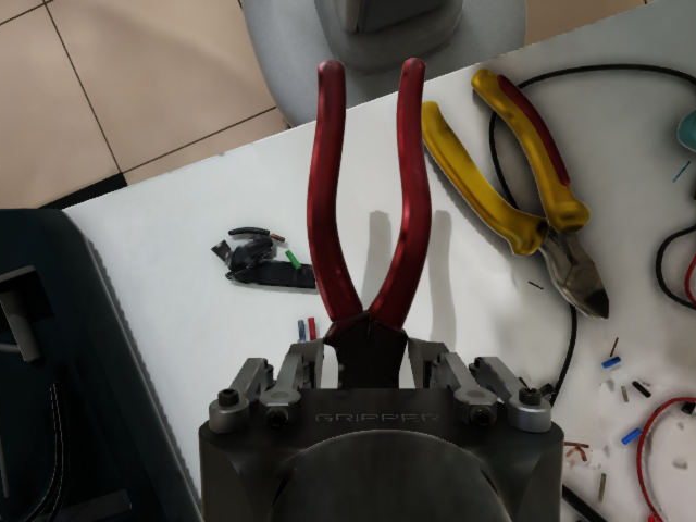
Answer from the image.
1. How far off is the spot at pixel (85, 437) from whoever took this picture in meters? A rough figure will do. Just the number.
0.29
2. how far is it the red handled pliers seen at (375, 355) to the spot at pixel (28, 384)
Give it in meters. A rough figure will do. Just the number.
0.24
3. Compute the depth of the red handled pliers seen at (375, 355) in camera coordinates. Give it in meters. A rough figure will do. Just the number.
0.22
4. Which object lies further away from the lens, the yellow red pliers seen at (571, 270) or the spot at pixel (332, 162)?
yellow red pliers seen at (571, 270)
